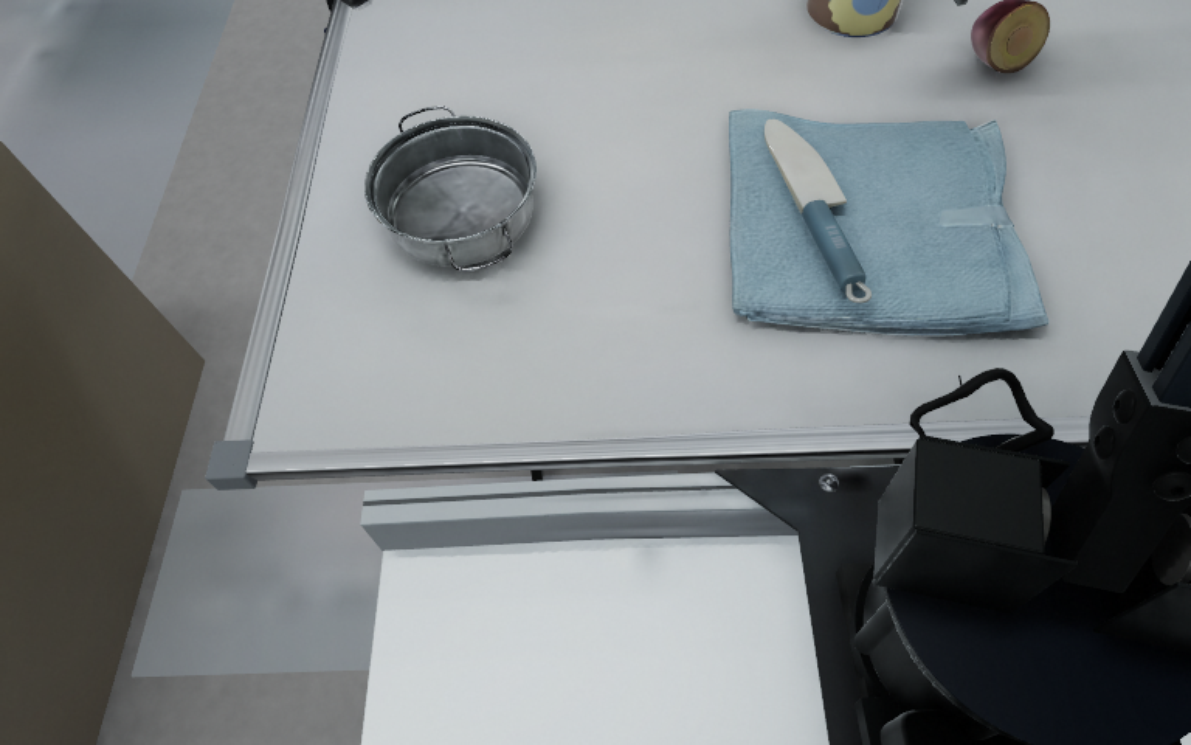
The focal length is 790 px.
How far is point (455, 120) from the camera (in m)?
0.473
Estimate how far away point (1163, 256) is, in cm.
42.9
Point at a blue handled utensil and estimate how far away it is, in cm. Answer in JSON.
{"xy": [788, 146], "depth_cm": 46.7}
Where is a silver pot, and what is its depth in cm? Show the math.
Position in the image: (444, 202)
Opposite edges: (369, 166), (531, 211)
Apparent span = √((531 − 369)² + (211 − 166)²) = 168 px
Actual span ≈ 9.8 cm
Depth = focal length × actual span ÷ apparent span = 790 × 9.8 ÷ 168 = 46.1 cm
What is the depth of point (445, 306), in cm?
43.5
